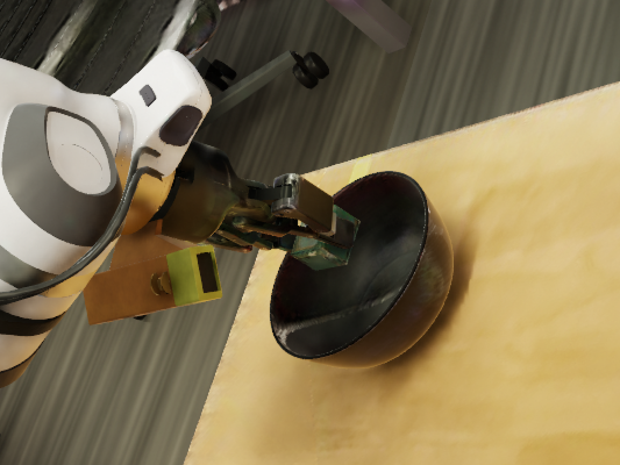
please estimate depth for the spot at 513,297
Report lengths in cm. Answer in a sentence.
I'd say 105.7 centimeters.
Which object, the spot at 427,360 or the spot at 251,376, has more distance to the camera? Answer in a sentence.
The spot at 251,376 is further.
What's the camera's distance to the green block at 334,257? Report lengths in cm. Answer in a sentence.
It's about 109.2 centimeters away.
Could you work out the distance between the spot at 454,297 and the green block at 334,257? Report lengths in cm. Tell me briefly.
About 10.0 centimeters, straight-line.
If I'm looking through this camera, how far away is the spot at 586,303? Report lengths in cm. Tell me briefly.
99.6 centimeters.
How far away does the spot at 454,297 sit from the point where this was shot? Report lengths in cm. Answer in a sentence.
It's 110.8 centimeters away.
From this vantage point, how far off is the spot at 468,298? Report lengths in cm. Tell me briefly.
Somewhere near 109.4 centimeters.
what depth is the spot at 604,137 at
Report lengths in cm. Tell me briefly.
Roughly 107.6 centimeters.
